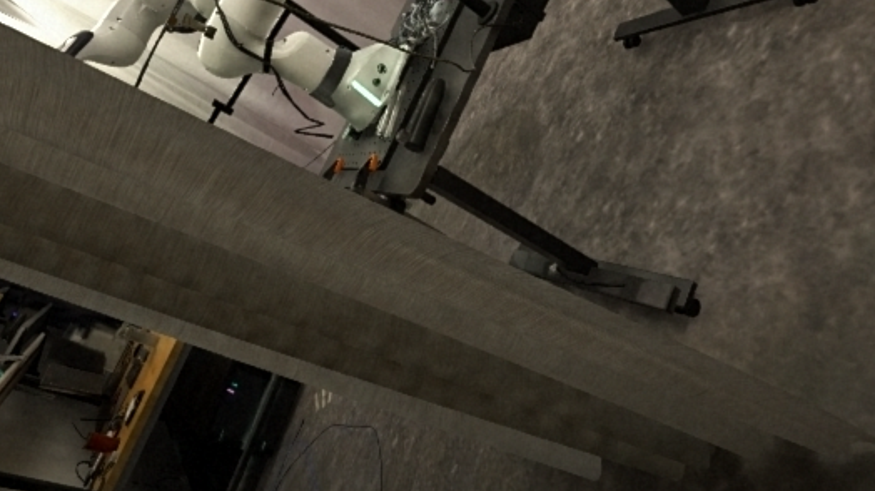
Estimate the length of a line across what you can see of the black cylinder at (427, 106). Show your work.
Actual size ~ 15.3 cm
Opposite edges: (407, 148), (442, 78)
Size in the image = sqrt((442 - 407)**2 + (148 - 78)**2) = 78 px
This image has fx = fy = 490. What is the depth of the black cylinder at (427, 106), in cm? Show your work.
Depth = focal length * actual size / size in the image = 490 * 15.3 / 78 = 96.1 cm
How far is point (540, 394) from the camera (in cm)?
79.9
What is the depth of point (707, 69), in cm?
153.2
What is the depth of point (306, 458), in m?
2.422
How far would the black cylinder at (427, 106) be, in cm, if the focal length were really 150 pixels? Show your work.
Depth = focal length * actual size / size in the image = 150 * 15.3 / 78 = 29.4 cm
